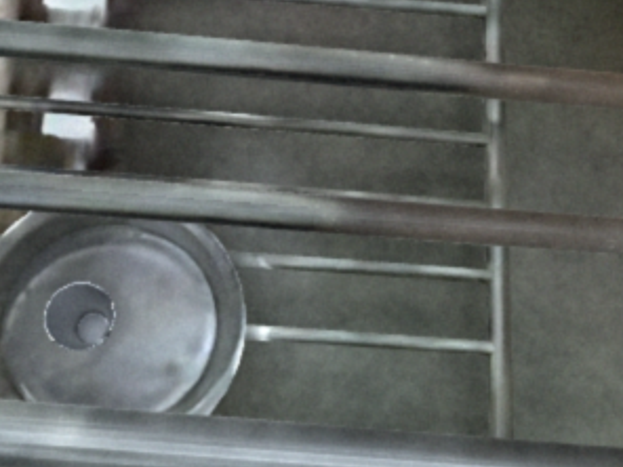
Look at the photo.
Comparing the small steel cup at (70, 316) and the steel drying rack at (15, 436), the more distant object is the small steel cup.
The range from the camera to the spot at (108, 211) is 13.1 inches.
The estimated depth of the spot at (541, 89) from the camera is 14.4 inches.
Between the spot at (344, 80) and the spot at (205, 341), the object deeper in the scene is the spot at (205, 341).
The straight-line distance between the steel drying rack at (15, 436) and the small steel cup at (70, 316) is 18.2 inches.
